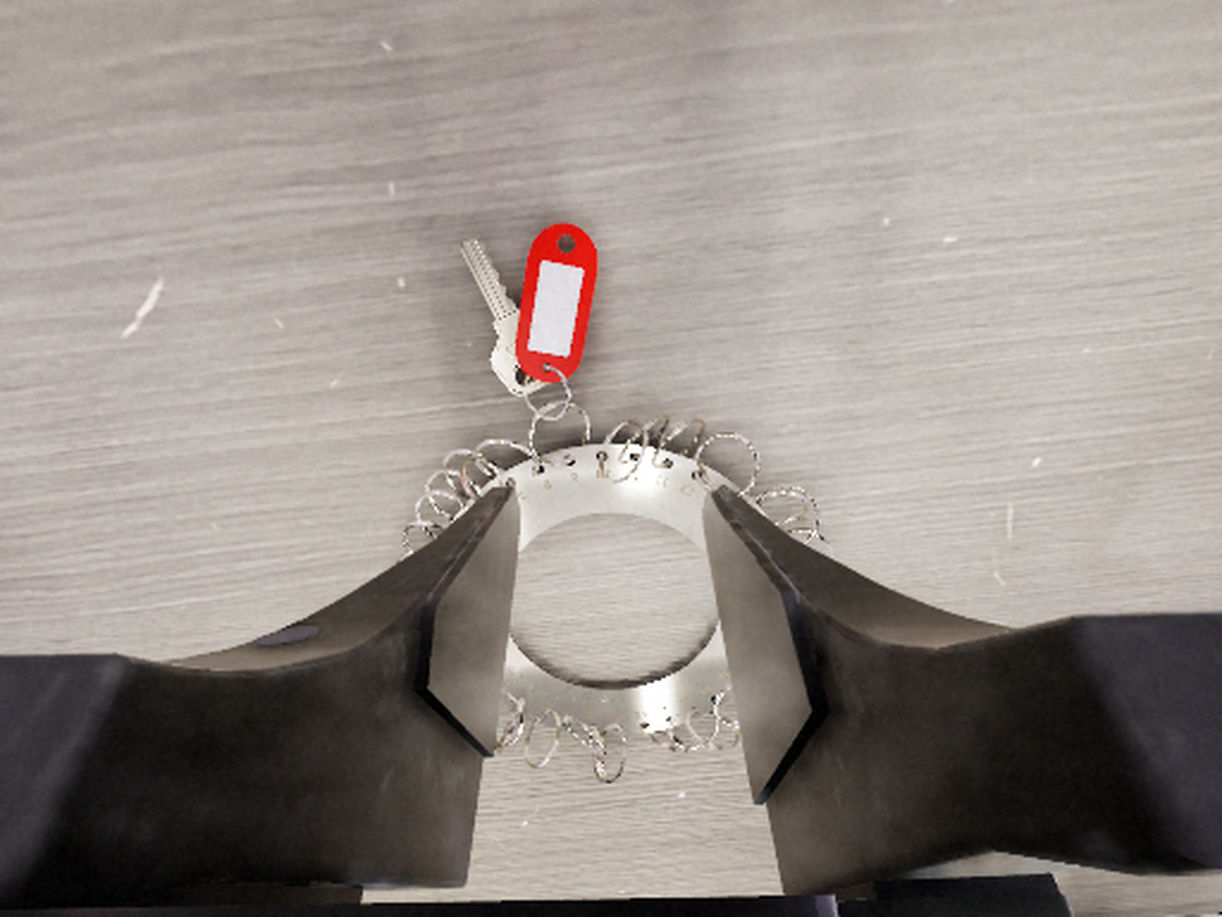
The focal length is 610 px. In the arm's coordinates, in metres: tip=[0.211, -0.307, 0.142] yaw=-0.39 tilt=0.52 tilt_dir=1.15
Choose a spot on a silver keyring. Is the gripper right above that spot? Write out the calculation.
Silver keyring: pixel (597, 490)
Spot straight below the gripper: (607, 387)
Error right in the picture ≈ -0.006 m
Error up in the picture ≈ -0.036 m
Picture right, in the arm's axes = (cos(yaw), sin(yaw)) = (cos(-0.39), sin(-0.39)) = (0.925, -0.380)
Picture up, in the arm's axes = (-sin(yaw), cos(yaw)) = (0.380, 0.925)
Move = error right × picture right + error up × picture up = -0.006 × (0.925, -0.380) + (-0.036) × (0.380, 0.925) = (-0.019, -0.031) m
Target = tip + move = (0.211, -0.307) + (-0.019, -0.031) = (0.192, -0.338) m
Length of the move = √((-0.019)² + (-0.031)²) = 0.036 m
Lined up (within 0.02 m)? 0.036 ≥ 0.02, so no
